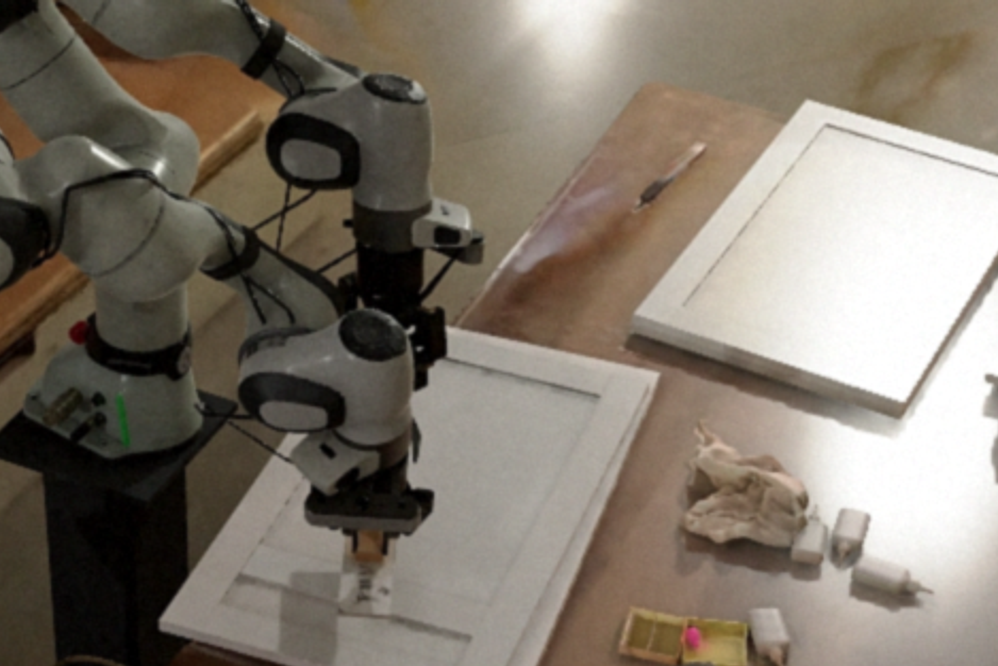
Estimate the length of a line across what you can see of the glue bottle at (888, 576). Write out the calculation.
Real size: about 6.7 cm
Edge pixels: (855, 565), (908, 583)
Size in the image = sqrt((908 - 855)^2 + (583 - 565)^2) = 56 px
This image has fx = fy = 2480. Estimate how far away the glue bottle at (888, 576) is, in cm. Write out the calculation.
Distance from the camera = focal length * real size / size in the image = 2480 * 6.7 / 56 = 296.7 cm
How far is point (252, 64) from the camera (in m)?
2.75
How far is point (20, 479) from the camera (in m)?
4.31
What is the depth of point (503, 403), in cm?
319.0
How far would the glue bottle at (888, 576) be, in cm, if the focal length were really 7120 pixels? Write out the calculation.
Distance from the camera = focal length * real size / size in the image = 7120 * 6.7 / 56 = 851.9 cm
